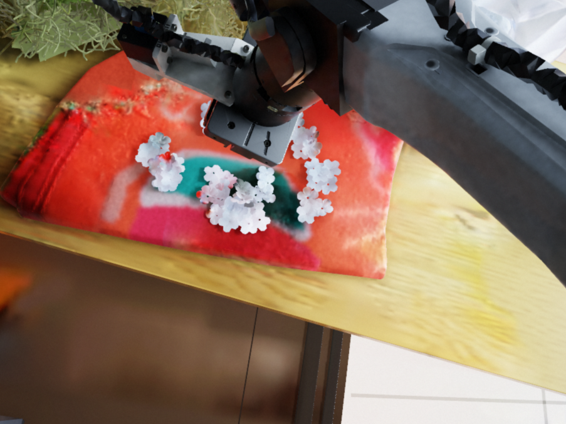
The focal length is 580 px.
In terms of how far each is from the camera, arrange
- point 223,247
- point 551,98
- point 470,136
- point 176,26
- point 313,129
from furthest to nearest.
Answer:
1. point 313,129
2. point 223,247
3. point 176,26
4. point 470,136
5. point 551,98

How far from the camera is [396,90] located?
0.845 ft

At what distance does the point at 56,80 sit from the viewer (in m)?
0.642

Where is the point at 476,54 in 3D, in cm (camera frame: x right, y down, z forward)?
(7.5, -6.1, 22.6)

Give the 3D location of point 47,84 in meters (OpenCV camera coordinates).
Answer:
(-0.255, -0.138, 0.640)

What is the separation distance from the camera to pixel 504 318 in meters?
0.607

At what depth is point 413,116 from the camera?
259 millimetres

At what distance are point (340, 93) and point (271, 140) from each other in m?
0.164

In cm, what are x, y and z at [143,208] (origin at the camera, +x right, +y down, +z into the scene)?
(-14.1, -0.4, 59.2)

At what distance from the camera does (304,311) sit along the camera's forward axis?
59.0cm

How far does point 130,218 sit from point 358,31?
1.276 ft

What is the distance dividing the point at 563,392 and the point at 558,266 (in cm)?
44.0

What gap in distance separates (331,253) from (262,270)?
0.073 metres

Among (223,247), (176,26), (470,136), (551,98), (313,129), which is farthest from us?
(313,129)

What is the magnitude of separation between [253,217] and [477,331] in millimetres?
262

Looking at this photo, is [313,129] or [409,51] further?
[313,129]

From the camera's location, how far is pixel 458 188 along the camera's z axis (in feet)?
2.126

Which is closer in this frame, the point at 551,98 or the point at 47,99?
the point at 551,98

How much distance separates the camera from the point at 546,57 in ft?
1.697

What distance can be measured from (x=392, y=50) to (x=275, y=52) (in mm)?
72

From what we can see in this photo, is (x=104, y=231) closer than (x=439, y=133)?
No

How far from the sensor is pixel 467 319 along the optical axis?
603mm

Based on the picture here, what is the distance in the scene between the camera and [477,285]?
616 mm
